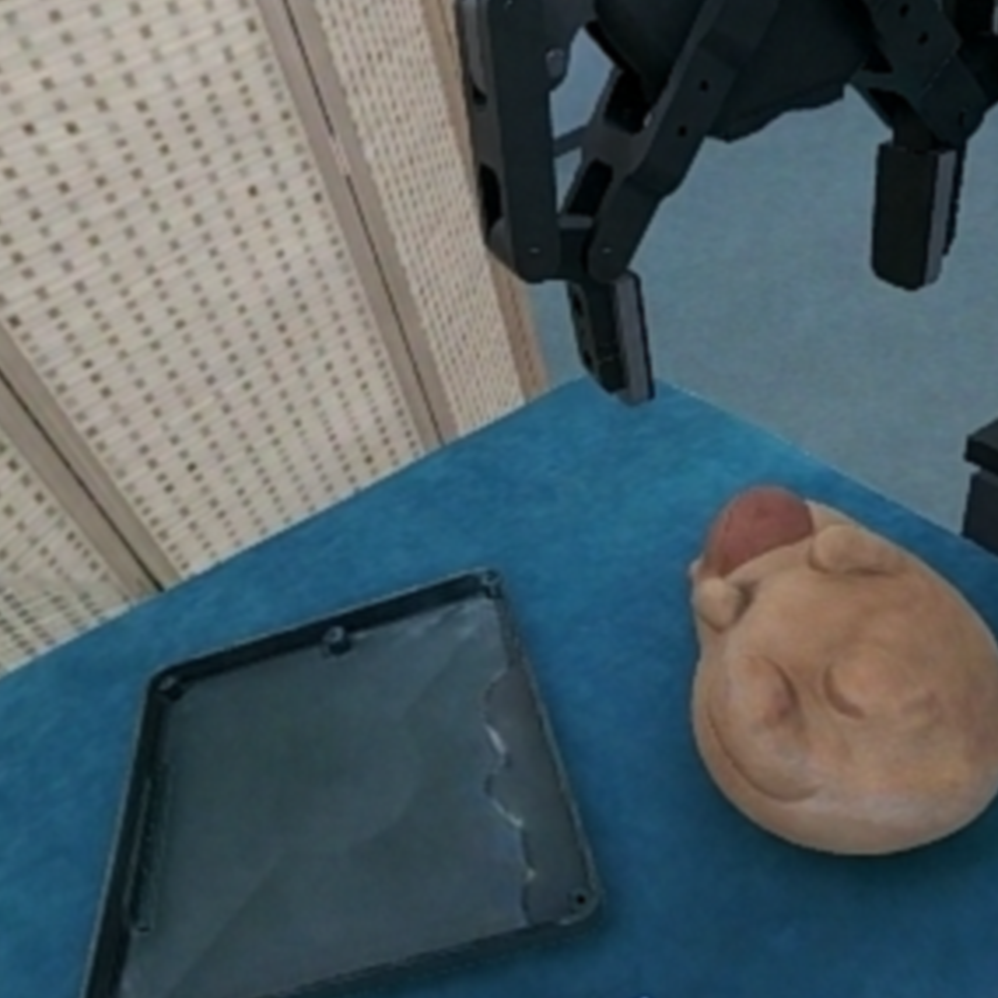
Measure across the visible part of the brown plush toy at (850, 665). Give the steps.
Actual span ≈ 14.6 cm
Opposite edges: (769, 829), (907, 553)
Apparent span = √((907 - 769)² + (829 - 553)²) = 309 px
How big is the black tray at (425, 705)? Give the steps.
Actual span ≈ 28.8 cm
Opposite edges: (109, 861), (556, 745)
Apparent span = √((556 - 109)² + (861 - 745)²) = 462 px
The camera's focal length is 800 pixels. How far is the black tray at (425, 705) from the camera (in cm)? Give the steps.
Depth = focal length × actual span / apparent span = 800 × 28.8 / 462 = 49.9 cm
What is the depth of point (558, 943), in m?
0.410
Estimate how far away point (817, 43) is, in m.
0.184
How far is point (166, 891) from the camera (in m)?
0.490
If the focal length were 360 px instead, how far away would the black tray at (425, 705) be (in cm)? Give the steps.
Depth = focal length × actual span / apparent span = 360 × 28.8 / 462 = 22.4 cm
